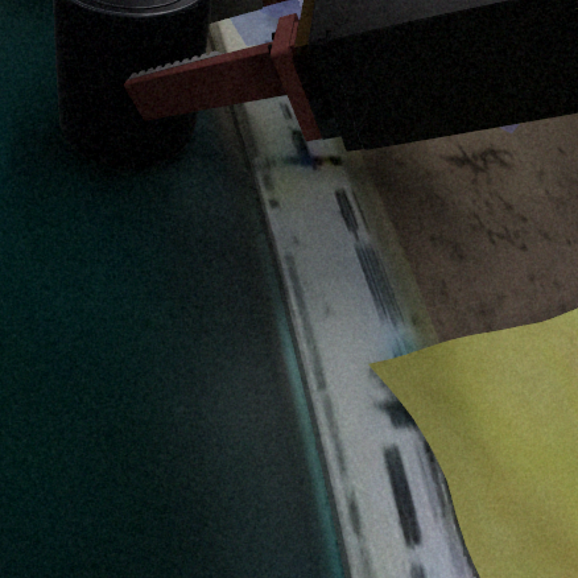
> whats closer to the camera pixel column 205, row 552 or pixel column 41, row 264
[A] pixel column 205, row 552
[B] pixel column 41, row 264
[A] pixel column 205, row 552
> whats closer to the camera pixel column 11, row 64 or pixel column 564, row 498
[A] pixel column 11, row 64
[B] pixel column 564, row 498
[B] pixel column 564, row 498
> whats closer to the camera pixel column 28, row 532 or pixel column 149, row 107
[A] pixel column 149, row 107
[B] pixel column 28, row 532
[B] pixel column 28, row 532
> Please determine how far apart pixel column 41, row 264 and pixel column 28, row 532 are.
[A] 4.4 inches
[B] 9.2 inches
[C] 2.1 inches
[A] 4.4 inches
> Estimate the camera's range to pixel column 516, row 376.
[A] 19.8 inches
[B] 9.8 inches
[C] 4.8 inches
[D] 2.4 inches
[B] 9.8 inches
